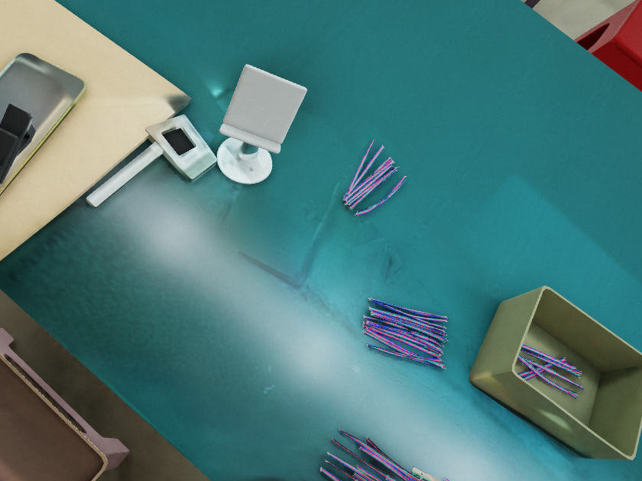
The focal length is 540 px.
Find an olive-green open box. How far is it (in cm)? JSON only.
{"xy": [587, 340], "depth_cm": 64.3}
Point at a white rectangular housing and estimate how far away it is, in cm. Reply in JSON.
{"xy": [169, 131], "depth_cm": 65.6}
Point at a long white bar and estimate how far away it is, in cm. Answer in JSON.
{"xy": [105, 194], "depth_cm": 60.0}
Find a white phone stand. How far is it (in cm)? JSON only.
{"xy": [264, 104], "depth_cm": 56.5}
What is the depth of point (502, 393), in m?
0.600
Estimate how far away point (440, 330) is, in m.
0.634
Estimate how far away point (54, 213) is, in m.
0.576
